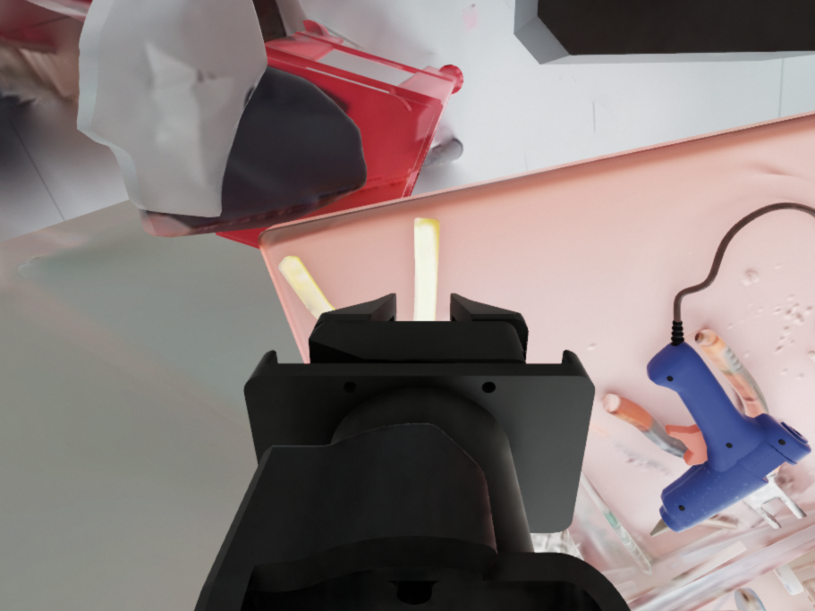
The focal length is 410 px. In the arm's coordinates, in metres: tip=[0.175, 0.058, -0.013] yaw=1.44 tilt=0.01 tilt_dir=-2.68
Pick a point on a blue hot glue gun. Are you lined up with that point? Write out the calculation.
Blue hot glue gun: at (720, 471)
Going straight down, the gripper lands at: (424, 275)
Error right in the image ~ 0.201 m
Error up in the image ~ -0.133 m
Image right, in the arm's axes = (cos(yaw), sin(yaw)) = (cos(1.44), sin(1.44)) = (0.130, 0.991)
Image up, in the arm's axes = (-sin(yaw), cos(yaw)) = (-0.991, 0.130)
Move = error right * image right + error up * image up = 0.201 * (0.130, 0.991) + (-0.133) * (-0.991, 0.130) = (0.158, 0.182) m
New position = tip + move = (0.175, 0.058) + (0.158, 0.182) = (0.333, 0.240) m
Length of the move = sqrt(0.158**2 + 0.182**2) = 0.241 m
Lined up (within 0.02 m)? 0.241 >= 0.02, so no
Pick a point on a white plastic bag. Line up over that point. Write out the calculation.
White plastic bag: at (171, 147)
Going straight down, the gripper lands at: (424, 275)
Error right in the image ~ -0.235 m
Error up in the image ~ 0.065 m
Image right, in the arm's axes = (cos(yaw), sin(yaw)) = (cos(1.44), sin(1.44)) = (0.130, 0.991)
Image up, in the arm's axes = (-sin(yaw), cos(yaw)) = (-0.991, 0.130)
Move = error right * image right + error up * image up = -0.235 * (0.130, 0.991) + 0.065 * (-0.991, 0.130) = (-0.095, -0.224) m
New position = tip + move = (0.175, 0.058) + (-0.095, -0.224) = (0.080, -0.166) m
Length of the move = sqrt((-0.095)**2 + (-0.224)**2) = 0.243 m
Lined up to begin with (within 0.02 m)? 0.243 >= 0.02, so no
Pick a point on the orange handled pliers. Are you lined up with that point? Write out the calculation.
Orange handled pliers: at (751, 388)
Going straight down, the gripper lands at: (424, 275)
Error right in the image ~ 0.222 m
Error up in the image ~ -0.081 m
Image right, in the arm's axes = (cos(yaw), sin(yaw)) = (cos(1.44), sin(1.44)) = (0.130, 0.991)
Image up, in the arm's axes = (-sin(yaw), cos(yaw)) = (-0.991, 0.130)
Move = error right * image right + error up * image up = 0.222 * (0.130, 0.991) + (-0.081) * (-0.991, 0.130) = (0.109, 0.209) m
New position = tip + move = (0.175, 0.058) + (0.109, 0.209) = (0.284, 0.267) m
Length of the move = sqrt(0.109**2 + 0.209**2) = 0.236 m
Lined up (within 0.02 m)? 0.236 >= 0.02, so no
